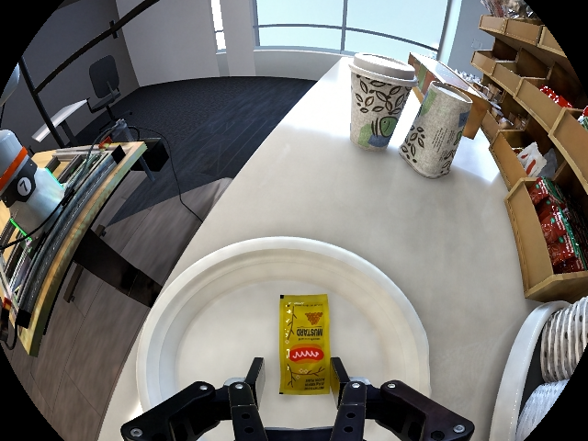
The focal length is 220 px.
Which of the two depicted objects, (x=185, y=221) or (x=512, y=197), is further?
(x=185, y=221)

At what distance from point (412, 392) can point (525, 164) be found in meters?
0.394

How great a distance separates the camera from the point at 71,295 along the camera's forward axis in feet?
2.773

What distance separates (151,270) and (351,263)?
1.305m

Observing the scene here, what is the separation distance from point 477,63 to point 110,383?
6.773ft

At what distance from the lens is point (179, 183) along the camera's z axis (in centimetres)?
149.9

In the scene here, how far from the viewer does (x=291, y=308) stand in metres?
0.161

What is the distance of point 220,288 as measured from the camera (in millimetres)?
169

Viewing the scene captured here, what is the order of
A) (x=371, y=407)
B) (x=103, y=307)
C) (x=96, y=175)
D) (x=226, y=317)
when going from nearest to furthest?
(x=371, y=407) < (x=226, y=317) < (x=96, y=175) < (x=103, y=307)

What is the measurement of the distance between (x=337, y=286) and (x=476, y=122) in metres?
0.432

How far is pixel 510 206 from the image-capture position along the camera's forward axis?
21.6 cm

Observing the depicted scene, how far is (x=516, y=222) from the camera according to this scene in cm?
19.6

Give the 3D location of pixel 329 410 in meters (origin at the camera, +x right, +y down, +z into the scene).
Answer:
(0.026, 0.137, 0.116)

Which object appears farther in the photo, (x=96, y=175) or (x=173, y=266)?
(x=173, y=266)

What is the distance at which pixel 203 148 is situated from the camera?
175.5 centimetres

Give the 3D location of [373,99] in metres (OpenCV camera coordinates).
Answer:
(0.092, -0.141, 0.217)

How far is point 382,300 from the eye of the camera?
0.150m
